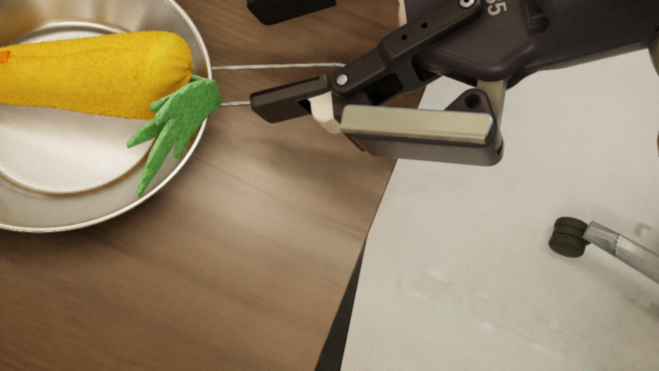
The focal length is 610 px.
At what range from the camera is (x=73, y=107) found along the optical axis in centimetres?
27.5

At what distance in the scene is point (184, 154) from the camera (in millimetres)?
272

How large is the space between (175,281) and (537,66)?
0.179 meters

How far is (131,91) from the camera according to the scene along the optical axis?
0.860ft

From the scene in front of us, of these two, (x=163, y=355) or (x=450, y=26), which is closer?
(x=450, y=26)

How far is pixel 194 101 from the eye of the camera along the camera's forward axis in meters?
0.254

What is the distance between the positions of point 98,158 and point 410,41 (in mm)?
156

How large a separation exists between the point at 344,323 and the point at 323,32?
11.14 inches

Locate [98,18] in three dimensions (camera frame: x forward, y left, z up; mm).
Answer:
(311, 117, 85)

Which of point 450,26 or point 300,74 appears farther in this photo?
point 300,74

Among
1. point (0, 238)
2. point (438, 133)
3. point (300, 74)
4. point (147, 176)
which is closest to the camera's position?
point (438, 133)

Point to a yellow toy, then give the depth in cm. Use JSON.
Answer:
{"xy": [50, 72], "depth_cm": 26.3}

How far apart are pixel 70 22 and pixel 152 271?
136 mm

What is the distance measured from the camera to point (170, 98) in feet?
0.794

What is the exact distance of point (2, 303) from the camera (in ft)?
0.870

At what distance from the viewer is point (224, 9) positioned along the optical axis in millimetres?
329

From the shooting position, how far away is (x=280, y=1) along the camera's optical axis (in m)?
0.284

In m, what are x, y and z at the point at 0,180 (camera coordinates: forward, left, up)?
(0.280, 0.150, 0.002)
